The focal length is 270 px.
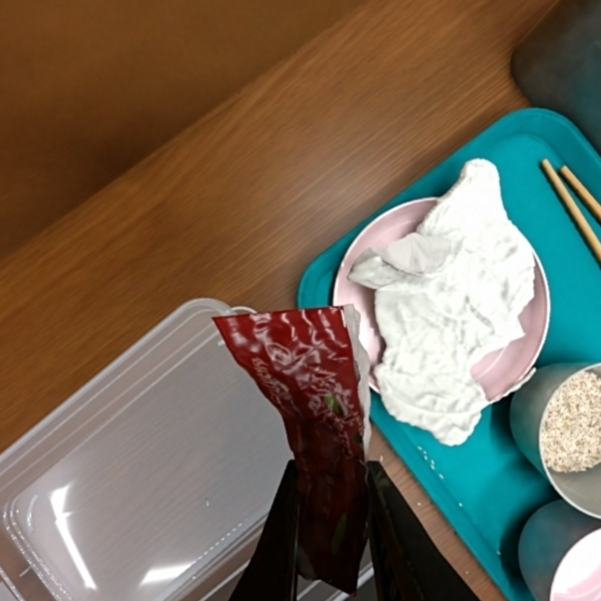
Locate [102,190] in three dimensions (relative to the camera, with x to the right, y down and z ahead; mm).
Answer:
(-192, -107, 266)

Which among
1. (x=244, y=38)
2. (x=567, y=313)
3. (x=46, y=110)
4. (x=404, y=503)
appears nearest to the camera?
(x=404, y=503)

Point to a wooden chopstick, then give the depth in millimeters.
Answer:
[583, 191], 252 millimeters

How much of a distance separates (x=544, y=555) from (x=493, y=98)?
40.5 cm

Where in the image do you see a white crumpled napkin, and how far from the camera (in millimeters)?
(472,252), 219 millimeters

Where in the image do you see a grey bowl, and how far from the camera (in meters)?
[588, 496], 0.221 meters

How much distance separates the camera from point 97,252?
26.5 cm

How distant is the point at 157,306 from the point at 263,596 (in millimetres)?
253

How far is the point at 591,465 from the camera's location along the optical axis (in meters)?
0.241

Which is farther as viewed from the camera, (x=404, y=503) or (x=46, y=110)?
(x=46, y=110)

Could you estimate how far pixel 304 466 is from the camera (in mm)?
84

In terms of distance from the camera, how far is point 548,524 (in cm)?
23.0

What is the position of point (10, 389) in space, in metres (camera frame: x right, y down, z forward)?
(-0.276, 0.084, 0.262)

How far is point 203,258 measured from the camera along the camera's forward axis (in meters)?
0.264

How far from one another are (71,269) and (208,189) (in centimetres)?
15.3

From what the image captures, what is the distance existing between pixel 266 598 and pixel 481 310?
23.9 cm

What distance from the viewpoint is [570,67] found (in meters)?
0.227

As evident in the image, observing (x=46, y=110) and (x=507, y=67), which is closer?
(x=46, y=110)

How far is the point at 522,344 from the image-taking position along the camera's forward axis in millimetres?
244

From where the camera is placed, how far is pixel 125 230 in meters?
0.265
